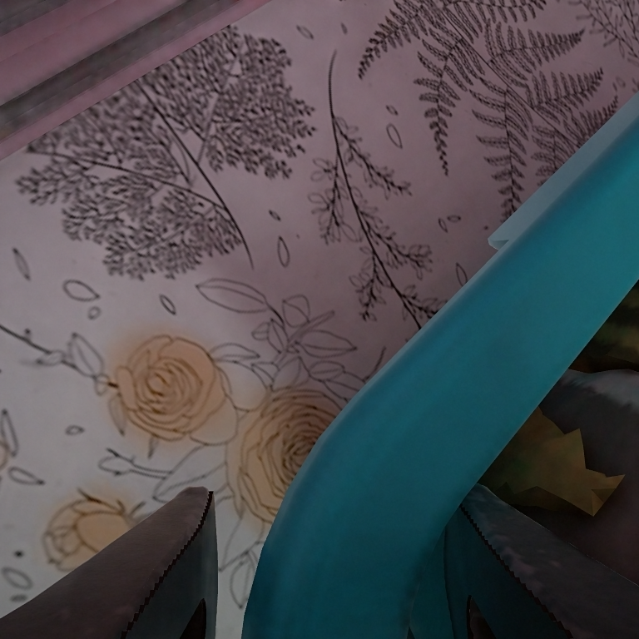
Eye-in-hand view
The distance separating the blue plastic basket at (512, 354) and the point at (513, 3) is roughly 0.21 m.
Depth-wise, of the blue plastic basket at (512, 354) and the point at (513, 3), the nearer is the blue plastic basket at (512, 354).
Measured in 3D, the distance from the point at (314, 427) to the point at (633, 490) is 0.10 m.
The camera's distance to the point at (256, 351) comes out to 0.17 m.
